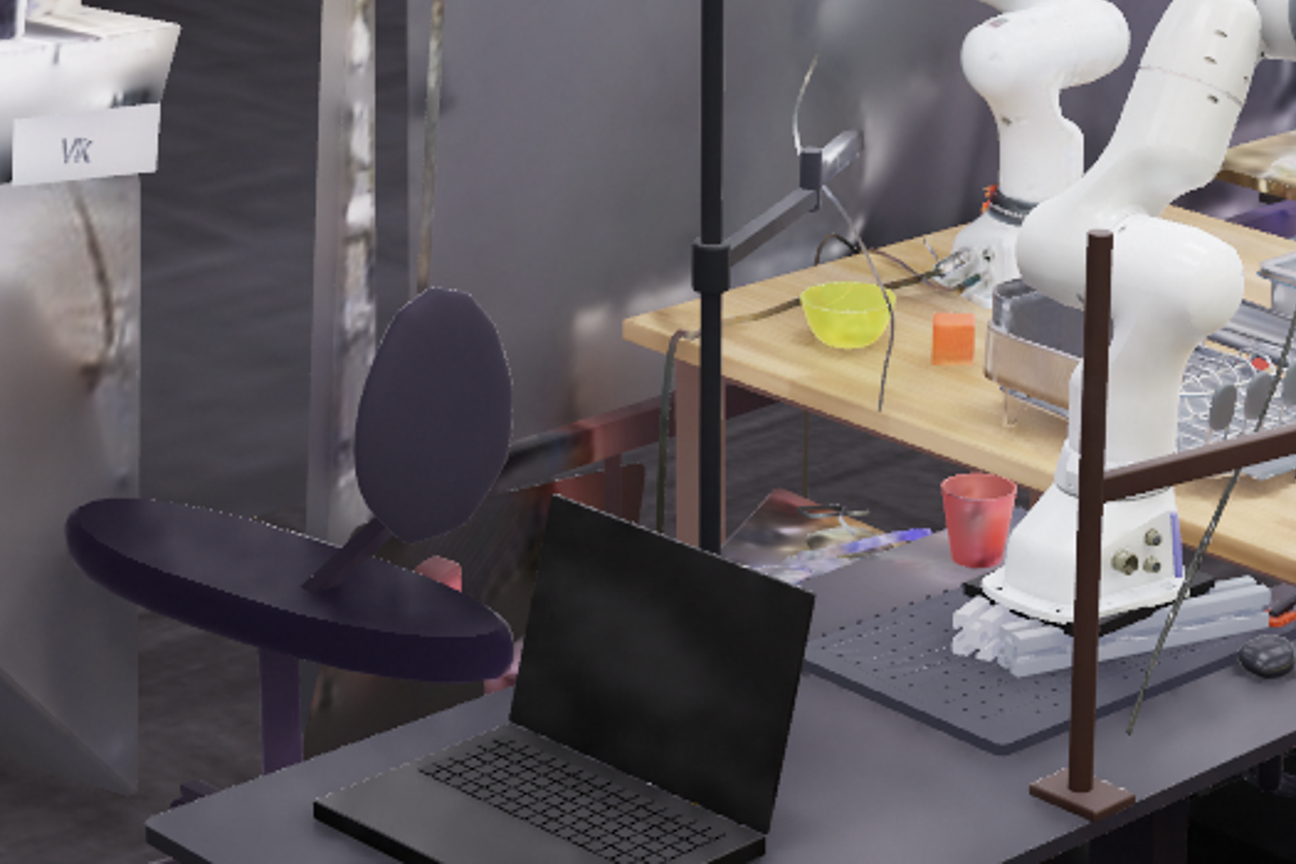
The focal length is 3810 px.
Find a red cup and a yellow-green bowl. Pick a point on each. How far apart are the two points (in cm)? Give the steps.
Red cup: pixel (973, 522), depth ≈ 411.7 cm
Yellow-green bowl: pixel (850, 307), depth ≈ 492.2 cm
Difference in the image plane ≈ 24.8 cm
Depth difference = 492.2 − 411.7 = 80.5 cm
Straight-line distance = √(difference in the image plane² + depth difference²) = √(24.8² + 80.5²) = 84.2 cm
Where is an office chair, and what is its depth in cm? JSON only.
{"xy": [159, 551], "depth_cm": 485.1}
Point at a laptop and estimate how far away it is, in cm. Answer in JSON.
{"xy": [633, 697], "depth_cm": 359.8}
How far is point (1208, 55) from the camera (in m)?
3.834
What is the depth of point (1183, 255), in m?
3.775
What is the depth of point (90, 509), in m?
4.984
